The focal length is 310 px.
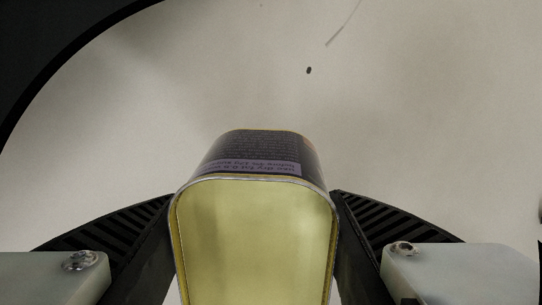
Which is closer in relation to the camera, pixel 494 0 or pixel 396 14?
pixel 396 14

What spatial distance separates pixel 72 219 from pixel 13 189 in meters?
0.038

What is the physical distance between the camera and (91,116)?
0.195 m

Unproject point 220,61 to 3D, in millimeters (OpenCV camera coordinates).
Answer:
(-35, -64, 214)

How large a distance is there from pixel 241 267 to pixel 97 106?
0.149 m

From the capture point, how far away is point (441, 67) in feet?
0.922

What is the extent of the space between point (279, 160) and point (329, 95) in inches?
6.32

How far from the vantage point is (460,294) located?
0.182 feet

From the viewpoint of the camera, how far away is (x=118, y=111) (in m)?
0.199

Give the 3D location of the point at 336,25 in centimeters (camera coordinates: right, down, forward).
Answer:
(5.1, -9.8, 23.7)

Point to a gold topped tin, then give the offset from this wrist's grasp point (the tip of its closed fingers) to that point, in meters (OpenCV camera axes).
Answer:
(288, 233), offset (0.012, 0.000, -0.035)

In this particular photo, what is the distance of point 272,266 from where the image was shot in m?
0.109

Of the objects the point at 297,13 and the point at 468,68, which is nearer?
the point at 297,13

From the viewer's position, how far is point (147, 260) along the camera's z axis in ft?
0.278

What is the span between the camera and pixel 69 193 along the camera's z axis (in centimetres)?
20.1

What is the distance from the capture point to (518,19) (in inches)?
11.76

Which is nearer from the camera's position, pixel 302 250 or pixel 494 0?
pixel 302 250

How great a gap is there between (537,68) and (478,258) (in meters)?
0.368
